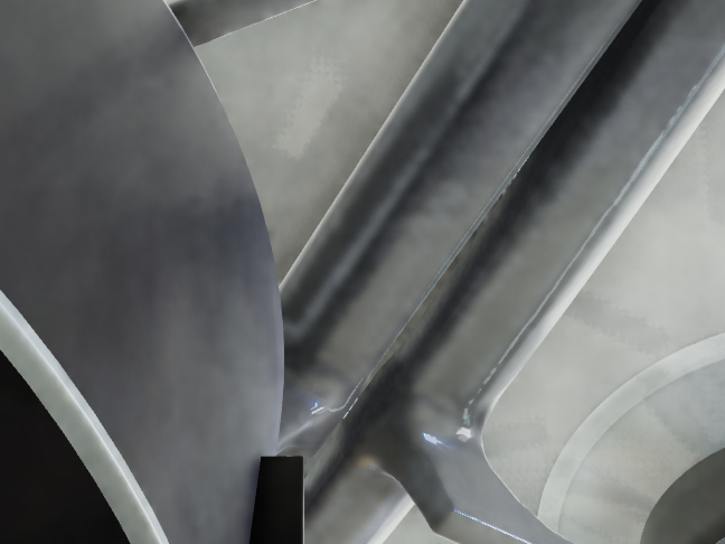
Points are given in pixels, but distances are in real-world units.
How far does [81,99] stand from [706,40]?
0.374ft

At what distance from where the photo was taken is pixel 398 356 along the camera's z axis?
226mm

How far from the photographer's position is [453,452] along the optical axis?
0.732 feet

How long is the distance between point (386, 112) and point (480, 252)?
0.039m

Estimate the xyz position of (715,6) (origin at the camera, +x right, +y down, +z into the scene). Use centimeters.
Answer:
(5.3, -4.0, 18.5)

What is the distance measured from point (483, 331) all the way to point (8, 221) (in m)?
0.138

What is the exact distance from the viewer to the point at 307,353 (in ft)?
0.716

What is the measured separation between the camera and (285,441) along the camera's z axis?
213 millimetres

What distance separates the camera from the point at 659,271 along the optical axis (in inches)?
9.94

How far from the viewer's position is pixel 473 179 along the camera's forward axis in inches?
7.89

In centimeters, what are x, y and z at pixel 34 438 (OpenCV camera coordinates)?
(-5.0, 2.5, 18.5)

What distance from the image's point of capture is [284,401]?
21.5 cm

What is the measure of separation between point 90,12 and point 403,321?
0.108 metres

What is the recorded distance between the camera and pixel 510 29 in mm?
190

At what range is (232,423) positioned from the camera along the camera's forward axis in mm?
117

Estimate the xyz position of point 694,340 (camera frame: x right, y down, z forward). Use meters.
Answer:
(0.070, 0.015, 0.261)

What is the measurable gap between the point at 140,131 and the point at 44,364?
4.0 centimetres
